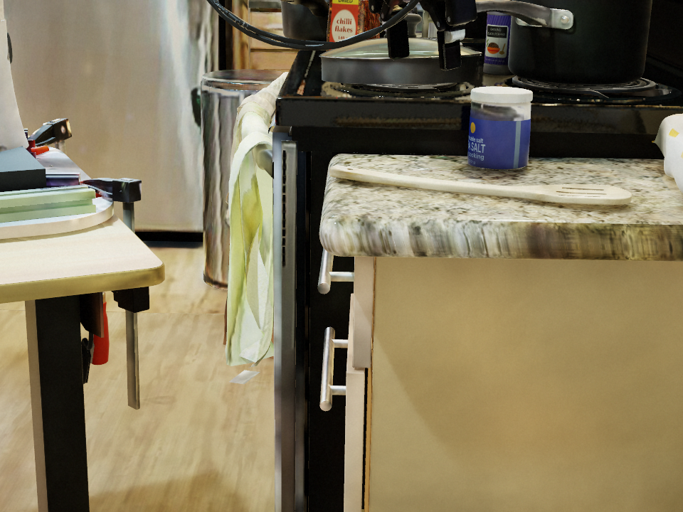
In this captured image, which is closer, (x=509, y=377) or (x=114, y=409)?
(x=509, y=377)

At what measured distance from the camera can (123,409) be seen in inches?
98.78

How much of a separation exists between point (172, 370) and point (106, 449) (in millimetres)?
439

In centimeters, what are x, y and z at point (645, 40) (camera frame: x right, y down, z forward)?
(38.1, -27.1, 131.6)

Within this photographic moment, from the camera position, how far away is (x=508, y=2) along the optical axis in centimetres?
121.8

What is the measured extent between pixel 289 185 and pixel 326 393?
27.7 cm

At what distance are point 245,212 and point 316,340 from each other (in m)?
0.203

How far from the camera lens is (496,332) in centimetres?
101.6

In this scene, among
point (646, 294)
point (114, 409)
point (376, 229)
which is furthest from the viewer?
point (114, 409)

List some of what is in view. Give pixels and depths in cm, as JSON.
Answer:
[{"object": "blue salt jar", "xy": [505, 124], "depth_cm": 111.6}, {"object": "drawer", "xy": [351, 451], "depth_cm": 105.1}]

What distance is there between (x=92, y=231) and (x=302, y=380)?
349 mm

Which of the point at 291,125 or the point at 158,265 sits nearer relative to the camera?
the point at 158,265

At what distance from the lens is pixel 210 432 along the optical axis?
2.402m

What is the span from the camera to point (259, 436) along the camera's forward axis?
7.834ft

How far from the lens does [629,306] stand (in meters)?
1.007

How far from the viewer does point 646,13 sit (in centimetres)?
130.0

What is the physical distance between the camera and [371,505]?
1.074m

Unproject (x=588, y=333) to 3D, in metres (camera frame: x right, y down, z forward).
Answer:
(0.238, 0.075, 1.015)
